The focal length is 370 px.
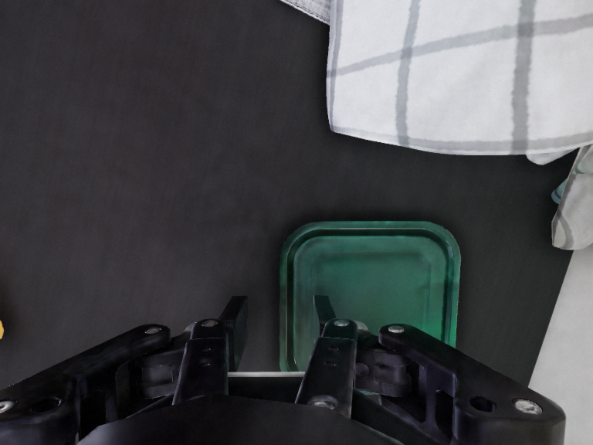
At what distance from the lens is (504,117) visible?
0.416 feet

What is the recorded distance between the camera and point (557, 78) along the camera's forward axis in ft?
0.395

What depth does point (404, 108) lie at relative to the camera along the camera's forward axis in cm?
14.1

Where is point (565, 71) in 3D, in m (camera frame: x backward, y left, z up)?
(-0.120, -0.087, 0.049)

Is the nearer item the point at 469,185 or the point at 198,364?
the point at 198,364

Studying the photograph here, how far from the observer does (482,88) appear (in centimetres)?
12.6

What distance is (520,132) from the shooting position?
12.7cm

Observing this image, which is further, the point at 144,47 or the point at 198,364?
the point at 144,47

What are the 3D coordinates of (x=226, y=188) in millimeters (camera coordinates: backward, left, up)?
(-184, 34, 17)

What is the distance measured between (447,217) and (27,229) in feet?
0.685

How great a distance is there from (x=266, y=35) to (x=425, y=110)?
0.086 m

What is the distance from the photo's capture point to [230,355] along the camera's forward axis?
14.3 centimetres

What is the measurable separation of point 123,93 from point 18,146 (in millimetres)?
56

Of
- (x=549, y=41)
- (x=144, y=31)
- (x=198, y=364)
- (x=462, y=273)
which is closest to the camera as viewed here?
(x=198, y=364)

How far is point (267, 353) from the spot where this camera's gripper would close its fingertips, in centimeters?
3.0

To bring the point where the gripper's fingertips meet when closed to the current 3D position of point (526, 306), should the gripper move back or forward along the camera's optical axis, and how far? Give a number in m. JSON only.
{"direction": "forward", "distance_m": 0.020}

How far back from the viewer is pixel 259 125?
0.181m

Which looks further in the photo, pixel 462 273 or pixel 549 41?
pixel 462 273

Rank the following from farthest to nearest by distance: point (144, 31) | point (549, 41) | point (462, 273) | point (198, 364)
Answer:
point (462, 273)
point (144, 31)
point (549, 41)
point (198, 364)

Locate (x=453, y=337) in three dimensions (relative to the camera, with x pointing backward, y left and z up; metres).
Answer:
(-0.193, -0.081, -0.059)

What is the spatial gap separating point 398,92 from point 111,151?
13.4cm

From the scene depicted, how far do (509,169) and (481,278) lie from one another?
0.190 feet

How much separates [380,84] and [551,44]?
2.22 inches

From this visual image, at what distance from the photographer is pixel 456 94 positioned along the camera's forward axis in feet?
0.429

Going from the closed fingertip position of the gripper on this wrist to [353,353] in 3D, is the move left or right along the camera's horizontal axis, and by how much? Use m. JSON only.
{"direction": "right", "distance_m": 0.023}

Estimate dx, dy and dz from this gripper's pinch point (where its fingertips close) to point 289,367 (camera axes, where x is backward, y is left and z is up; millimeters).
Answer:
(-15, -4, -31)

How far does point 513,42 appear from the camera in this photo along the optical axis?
0.118m
